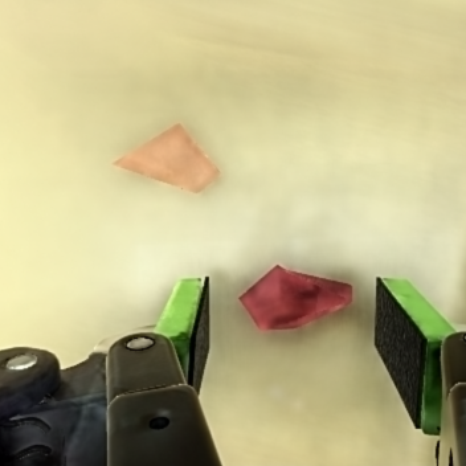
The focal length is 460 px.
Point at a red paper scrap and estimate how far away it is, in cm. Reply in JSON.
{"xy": [293, 307], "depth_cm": 15.2}
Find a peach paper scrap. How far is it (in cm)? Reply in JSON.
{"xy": [187, 166], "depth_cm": 16.0}
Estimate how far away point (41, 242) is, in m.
0.157
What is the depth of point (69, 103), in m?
0.163
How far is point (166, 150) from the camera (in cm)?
15.9
